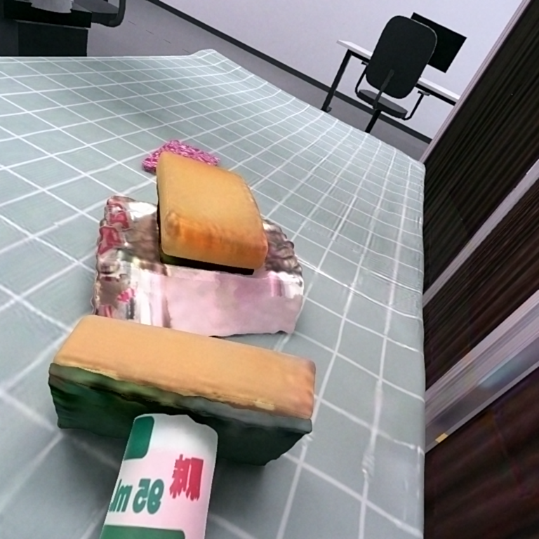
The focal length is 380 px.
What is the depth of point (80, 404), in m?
0.154
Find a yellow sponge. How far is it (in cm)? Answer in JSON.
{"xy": [207, 208], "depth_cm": 25.5}
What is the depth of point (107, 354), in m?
0.145
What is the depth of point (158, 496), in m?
0.134
